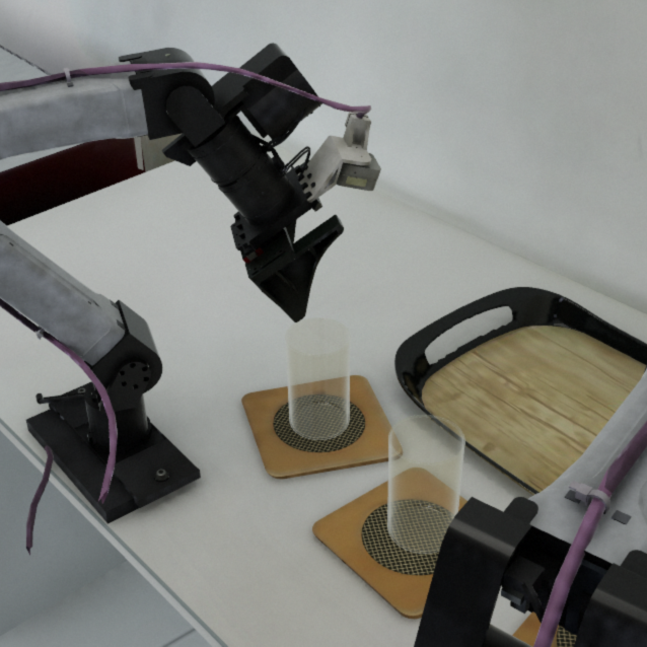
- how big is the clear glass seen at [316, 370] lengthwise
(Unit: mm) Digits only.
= 132
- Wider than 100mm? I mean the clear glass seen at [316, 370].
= no
